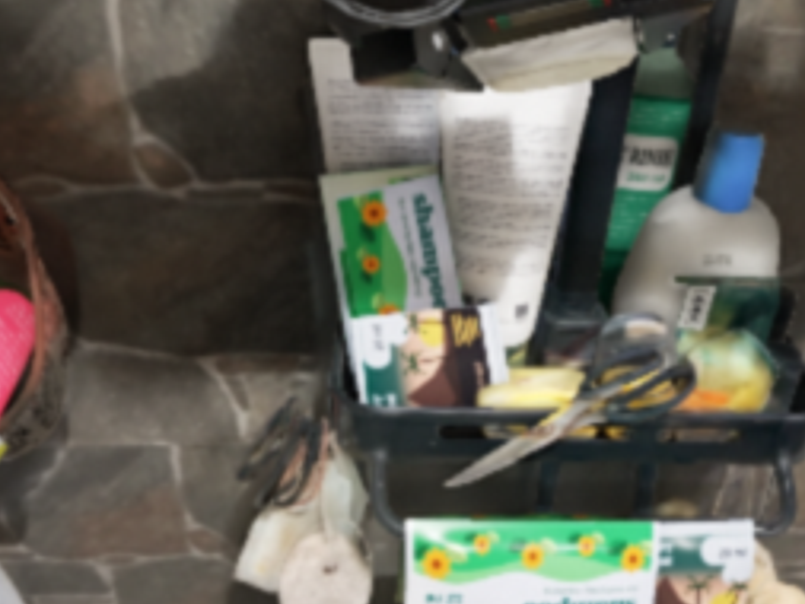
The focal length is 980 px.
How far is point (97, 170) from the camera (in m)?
0.553
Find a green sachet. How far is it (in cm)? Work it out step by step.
Location: (377, 243)
Edge pixels: (386, 184), (410, 311)
Apparent span = √((410 - 386)² + (311 - 184)²) = 129 px
Actual span ≈ 6.9 cm
Distance = focal length × actual span / apparent span = 980 × 6.9 / 129 = 52.4 cm
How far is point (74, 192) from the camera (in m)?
0.559
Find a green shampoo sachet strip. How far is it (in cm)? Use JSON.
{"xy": [548, 580], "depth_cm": 53.5}
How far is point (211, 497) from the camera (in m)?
0.719
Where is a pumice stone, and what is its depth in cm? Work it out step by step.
Location: (310, 583)
Edge pixels: (280, 581), (372, 581)
Apparent span = 372 - 280 = 92 px
Actual span ≈ 5.8 cm
Distance = focal length × actual span / apparent span = 980 × 5.8 / 92 = 61.8 cm
